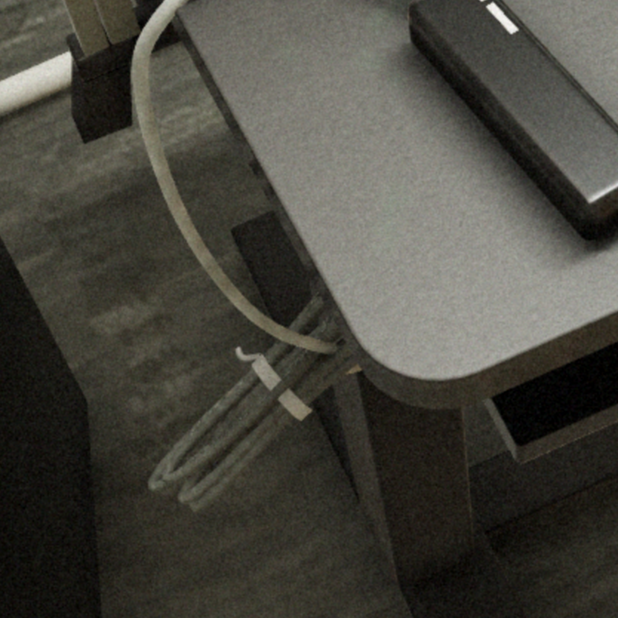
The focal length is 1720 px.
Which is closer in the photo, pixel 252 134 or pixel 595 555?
pixel 252 134

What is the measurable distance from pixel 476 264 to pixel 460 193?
27 millimetres

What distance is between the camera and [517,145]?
0.547 meters

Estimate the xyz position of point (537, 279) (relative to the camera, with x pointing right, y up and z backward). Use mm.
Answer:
(71, 9, -542)

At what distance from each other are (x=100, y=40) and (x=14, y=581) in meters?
0.644

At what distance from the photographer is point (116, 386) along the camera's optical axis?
1.616m

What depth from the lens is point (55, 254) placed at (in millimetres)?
1689

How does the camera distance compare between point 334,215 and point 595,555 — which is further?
point 595,555

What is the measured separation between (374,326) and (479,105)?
81mm

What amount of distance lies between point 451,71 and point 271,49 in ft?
0.220

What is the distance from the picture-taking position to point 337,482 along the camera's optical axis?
5.085 ft

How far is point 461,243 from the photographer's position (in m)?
0.550

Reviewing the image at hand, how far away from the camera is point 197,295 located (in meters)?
1.651

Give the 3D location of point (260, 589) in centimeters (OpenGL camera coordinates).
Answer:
(-4.3, -24.1, -151.3)

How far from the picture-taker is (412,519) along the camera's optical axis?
1.342m

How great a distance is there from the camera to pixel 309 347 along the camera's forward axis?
88.8cm
